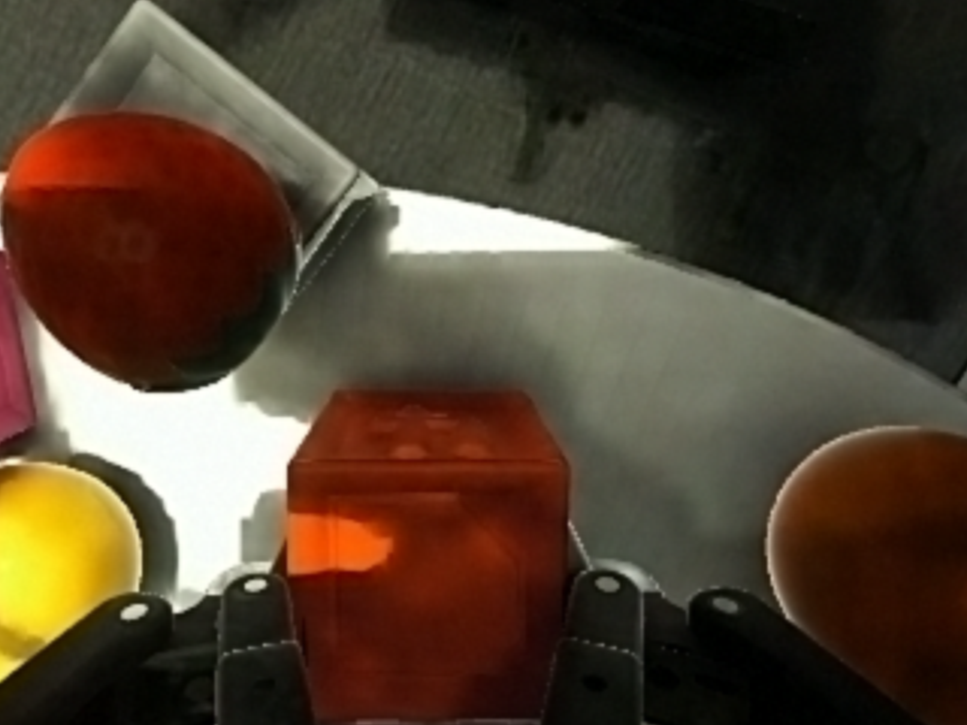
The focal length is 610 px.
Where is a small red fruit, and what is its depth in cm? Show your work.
Location: (158, 291)
Endpoints: (84, 364), (202, 130)
Size in pixels = √((202 - 84)² + (364 - 130)²) = 262 px
Actual size ≈ 4.0 cm
Depth = focal length · actual size / size in pixels = 610 · 4.0 / 262 = 9.3 cm
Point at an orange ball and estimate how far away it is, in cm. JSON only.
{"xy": [911, 602], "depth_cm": 12.8}
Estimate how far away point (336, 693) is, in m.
0.120
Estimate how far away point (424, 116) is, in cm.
89.3
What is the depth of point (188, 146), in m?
0.090
